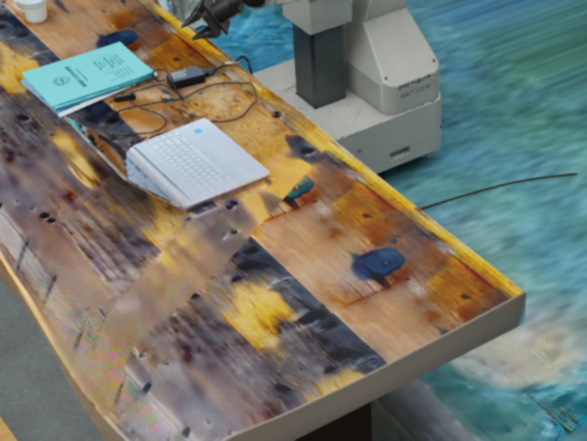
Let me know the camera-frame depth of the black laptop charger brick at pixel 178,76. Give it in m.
Close to 3.67 metres.
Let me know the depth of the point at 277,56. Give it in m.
Close to 5.16 metres.
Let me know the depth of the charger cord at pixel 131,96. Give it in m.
Close to 3.64 metres.
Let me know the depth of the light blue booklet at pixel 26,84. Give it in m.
Close to 3.71 metres.
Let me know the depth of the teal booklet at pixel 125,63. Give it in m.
Close to 3.75 metres.
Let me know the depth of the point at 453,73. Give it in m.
Close to 4.99 metres.
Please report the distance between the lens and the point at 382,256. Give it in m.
Maybe 3.05 metres.
